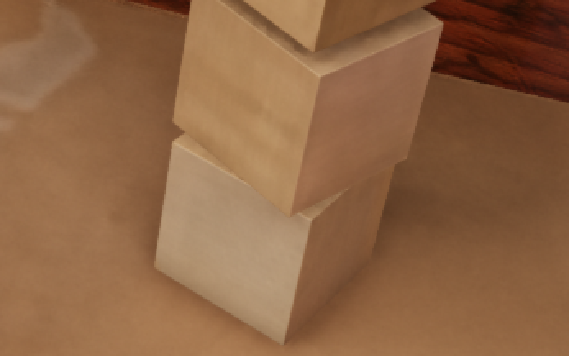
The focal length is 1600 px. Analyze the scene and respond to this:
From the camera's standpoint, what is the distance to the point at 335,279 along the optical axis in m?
0.585

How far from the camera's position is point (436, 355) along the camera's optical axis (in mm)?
580

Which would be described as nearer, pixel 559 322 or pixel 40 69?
pixel 559 322

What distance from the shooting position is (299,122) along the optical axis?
50.9cm

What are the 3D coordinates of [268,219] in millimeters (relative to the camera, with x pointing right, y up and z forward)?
(-6, -14, 544)

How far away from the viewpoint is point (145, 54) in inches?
27.28

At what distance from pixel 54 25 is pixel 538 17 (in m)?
0.241

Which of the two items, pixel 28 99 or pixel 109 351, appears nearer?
pixel 109 351

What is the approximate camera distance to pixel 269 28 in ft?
1.674

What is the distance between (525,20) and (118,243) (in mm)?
276

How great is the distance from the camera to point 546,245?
639 millimetres

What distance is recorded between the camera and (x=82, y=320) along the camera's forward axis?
0.564 m

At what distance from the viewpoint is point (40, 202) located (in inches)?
23.92

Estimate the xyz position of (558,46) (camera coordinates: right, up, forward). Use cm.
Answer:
(13.1, 6.3, 76.7)

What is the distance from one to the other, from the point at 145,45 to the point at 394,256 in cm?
15.8

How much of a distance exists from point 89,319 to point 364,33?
0.144 meters

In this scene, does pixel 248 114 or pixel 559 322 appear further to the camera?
pixel 559 322

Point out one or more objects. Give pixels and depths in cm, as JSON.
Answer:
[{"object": "wooden block", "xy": [286, 264], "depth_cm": 54.9}]
